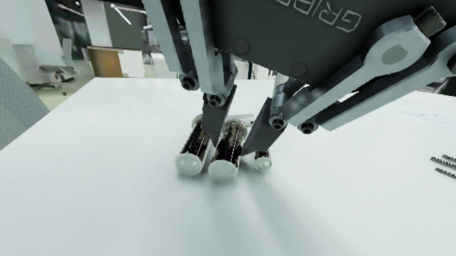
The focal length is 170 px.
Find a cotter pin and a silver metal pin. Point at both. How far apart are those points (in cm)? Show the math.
Cotter pin: at (444, 162), depth ≈ 16.3 cm
Silver metal pin: at (229, 157), depth ≈ 11.3 cm
Gap in the image plane ≈ 20.3 cm
Depth gap = 16.3 - 11.3 = 5.0 cm
Straight-line distance = sqrt(gap in the image plane^2 + depth gap^2) = sqrt(20.3^2 + 5.0^2) = 20.9 cm
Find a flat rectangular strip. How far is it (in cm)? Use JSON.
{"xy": [415, 113], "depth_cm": 33.6}
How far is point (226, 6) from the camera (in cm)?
4.6
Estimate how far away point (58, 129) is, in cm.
17.3
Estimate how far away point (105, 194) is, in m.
0.102
